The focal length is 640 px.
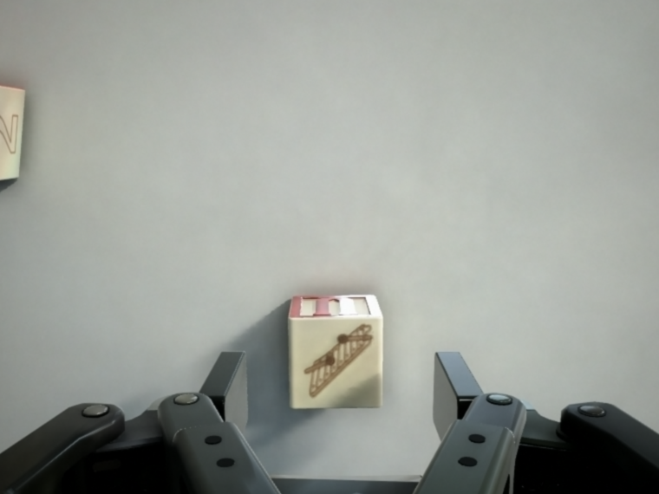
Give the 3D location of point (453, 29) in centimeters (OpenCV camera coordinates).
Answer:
(4.2, -7.4, 21.7)

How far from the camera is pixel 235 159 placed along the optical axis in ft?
0.733

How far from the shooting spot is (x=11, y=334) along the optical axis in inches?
9.17

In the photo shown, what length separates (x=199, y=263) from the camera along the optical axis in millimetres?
229

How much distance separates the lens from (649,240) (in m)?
0.230

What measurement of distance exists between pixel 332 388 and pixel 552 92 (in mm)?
125

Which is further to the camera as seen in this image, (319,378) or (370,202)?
(370,202)

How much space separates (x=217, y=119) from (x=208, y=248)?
0.148ft

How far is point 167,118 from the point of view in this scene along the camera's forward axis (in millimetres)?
221

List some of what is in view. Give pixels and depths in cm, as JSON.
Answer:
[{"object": "letter block", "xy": [349, 372], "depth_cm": 20.5}]

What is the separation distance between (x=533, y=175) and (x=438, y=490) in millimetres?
152

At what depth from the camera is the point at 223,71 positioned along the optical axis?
218 mm

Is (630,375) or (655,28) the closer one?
(655,28)

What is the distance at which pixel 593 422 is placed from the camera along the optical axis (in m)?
0.131

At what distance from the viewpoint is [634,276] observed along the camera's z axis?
23.2 cm

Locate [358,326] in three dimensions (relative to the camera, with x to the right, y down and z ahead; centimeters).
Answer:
(0.9, 2.5, 20.3)

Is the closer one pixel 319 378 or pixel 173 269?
pixel 319 378

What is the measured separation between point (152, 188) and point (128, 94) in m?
0.032
